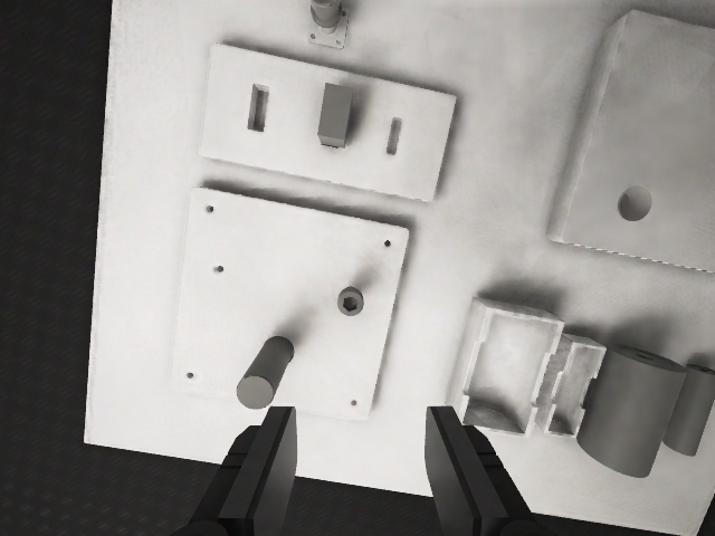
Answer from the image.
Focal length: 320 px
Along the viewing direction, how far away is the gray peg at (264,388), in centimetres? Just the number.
13

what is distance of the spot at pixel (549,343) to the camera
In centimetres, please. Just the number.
17

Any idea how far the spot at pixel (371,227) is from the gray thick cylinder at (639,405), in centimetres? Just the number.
16

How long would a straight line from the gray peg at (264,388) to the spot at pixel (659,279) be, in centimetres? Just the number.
21

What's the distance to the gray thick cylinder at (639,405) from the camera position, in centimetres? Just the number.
16

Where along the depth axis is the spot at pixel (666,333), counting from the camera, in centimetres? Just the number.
18

